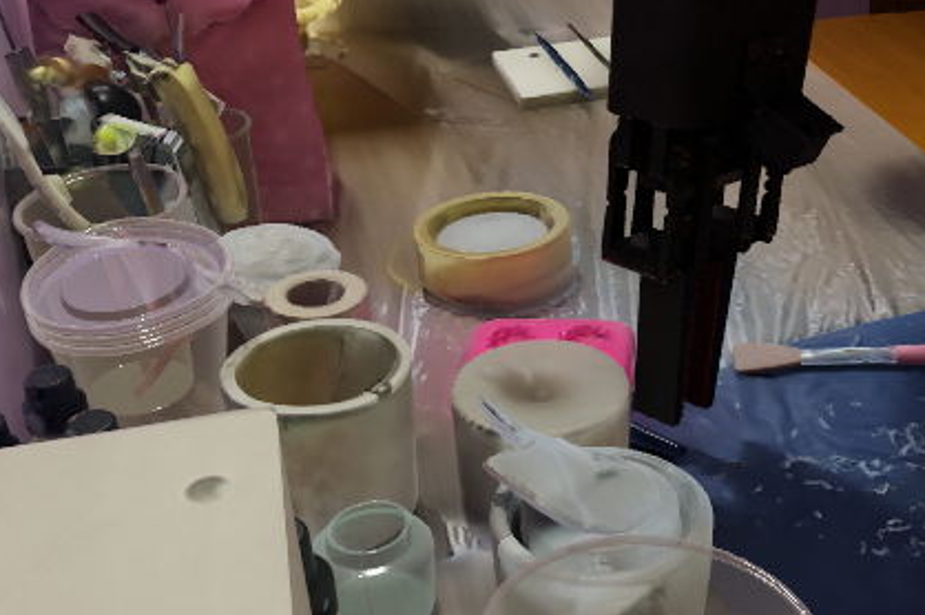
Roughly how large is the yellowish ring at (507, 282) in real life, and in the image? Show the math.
Physical size ≈ 8.8 cm
Edges: (416, 256), (572, 242)
Apparent size = √((572 − 416)² + (256 − 242)²) = 157 px
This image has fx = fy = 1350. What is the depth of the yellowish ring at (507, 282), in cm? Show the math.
Distance from the camera = focal length × physical size ÷ apparent size = 1350 × 8.8 ÷ 157 = 75.7 cm
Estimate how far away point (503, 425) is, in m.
0.505
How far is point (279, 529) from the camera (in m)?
0.292
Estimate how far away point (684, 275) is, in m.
0.556
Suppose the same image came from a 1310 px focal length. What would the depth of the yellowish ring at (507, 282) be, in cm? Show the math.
Distance from the camera = focal length × physical size ÷ apparent size = 1310 × 8.8 ÷ 157 = 73.4 cm
